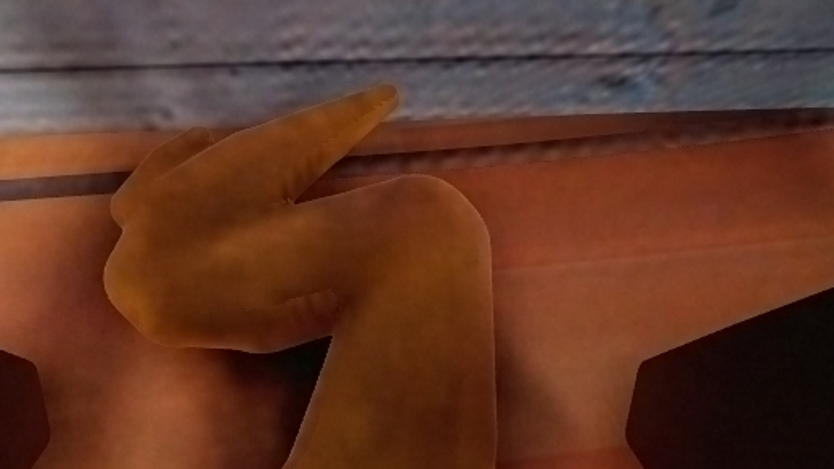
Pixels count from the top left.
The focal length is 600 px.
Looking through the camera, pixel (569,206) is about 102 mm away.
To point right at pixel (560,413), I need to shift 31 mm right and 8 mm down.
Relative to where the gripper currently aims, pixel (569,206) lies 39 mm right and 15 mm up.
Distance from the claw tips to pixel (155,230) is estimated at 31 mm.
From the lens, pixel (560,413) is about 85 mm away.
